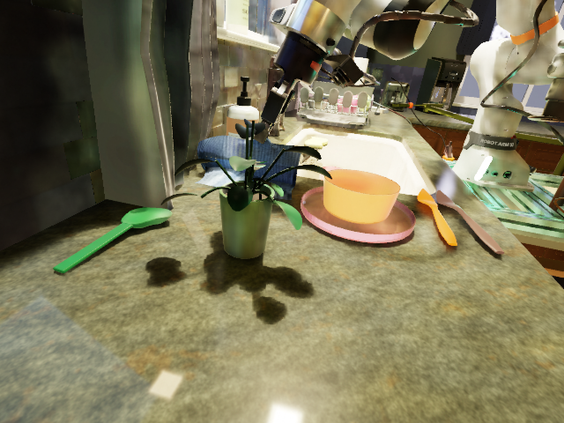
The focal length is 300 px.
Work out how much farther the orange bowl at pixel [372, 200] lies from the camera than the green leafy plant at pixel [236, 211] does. Estimated 0.119 meters.
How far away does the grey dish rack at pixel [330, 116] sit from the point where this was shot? 1.380 meters from the camera.
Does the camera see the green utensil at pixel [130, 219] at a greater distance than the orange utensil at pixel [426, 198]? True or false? False.
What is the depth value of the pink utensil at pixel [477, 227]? Its depth is about 0.469 meters.
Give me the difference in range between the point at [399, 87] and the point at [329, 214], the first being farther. About 1.532 meters further away.
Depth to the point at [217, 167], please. That's 0.593 meters.
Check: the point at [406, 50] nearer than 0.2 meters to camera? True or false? False.
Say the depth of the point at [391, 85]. Maybe 2.025 meters.
